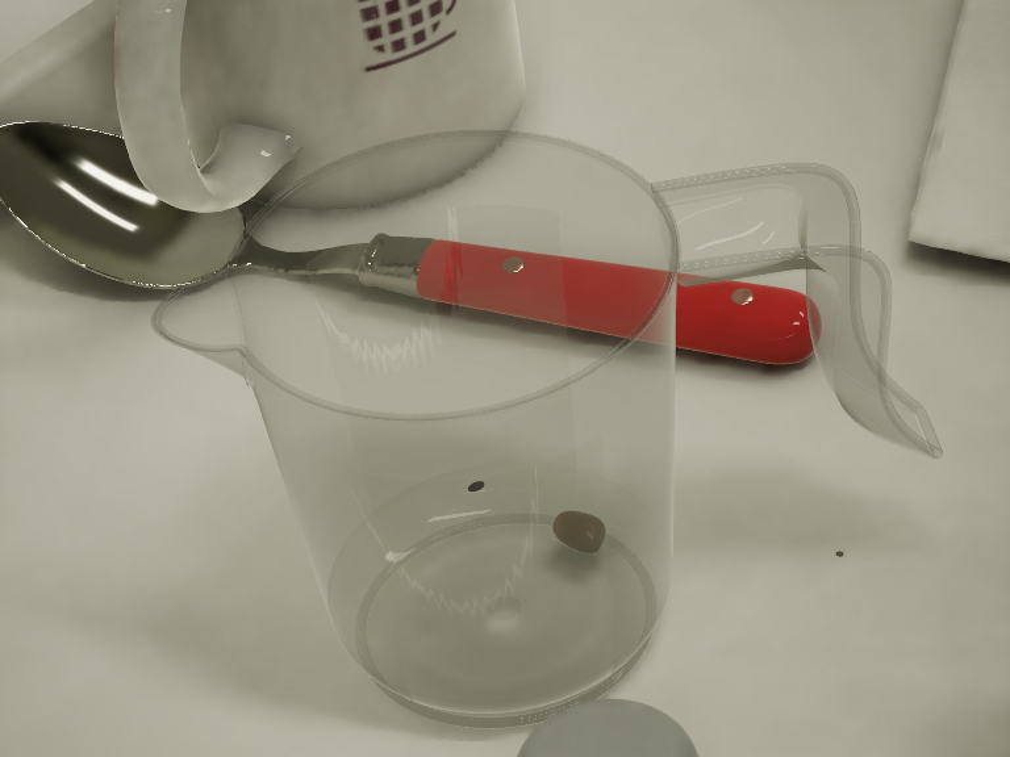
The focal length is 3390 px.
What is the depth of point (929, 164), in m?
0.734
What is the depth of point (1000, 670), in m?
0.623
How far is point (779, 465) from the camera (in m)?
0.673
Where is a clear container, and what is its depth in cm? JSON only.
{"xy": [391, 274], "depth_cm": 63.7}
